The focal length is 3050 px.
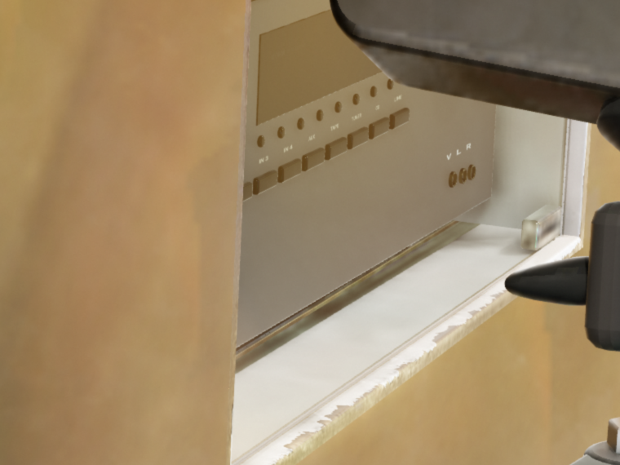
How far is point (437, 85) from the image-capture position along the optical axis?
73.6 centimetres

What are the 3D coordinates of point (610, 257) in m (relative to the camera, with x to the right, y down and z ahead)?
(0.069, 0.006, 0.696)

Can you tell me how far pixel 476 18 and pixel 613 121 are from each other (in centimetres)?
4.1

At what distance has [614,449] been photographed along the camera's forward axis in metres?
0.707

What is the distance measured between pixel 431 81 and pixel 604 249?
67 millimetres

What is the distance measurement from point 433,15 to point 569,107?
3.9 centimetres

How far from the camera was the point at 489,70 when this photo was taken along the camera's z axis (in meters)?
0.708

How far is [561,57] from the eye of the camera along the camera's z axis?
698 mm

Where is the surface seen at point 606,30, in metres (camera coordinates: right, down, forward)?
(0.068, -0.046, 0.697)

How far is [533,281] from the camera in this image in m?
0.707

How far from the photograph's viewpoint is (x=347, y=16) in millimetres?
722

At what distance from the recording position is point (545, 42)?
70.1 cm

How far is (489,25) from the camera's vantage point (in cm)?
70.8

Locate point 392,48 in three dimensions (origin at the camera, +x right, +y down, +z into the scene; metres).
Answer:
(0.020, -0.043, 0.718)

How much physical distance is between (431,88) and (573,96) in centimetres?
4.6

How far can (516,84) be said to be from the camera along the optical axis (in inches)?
28.05
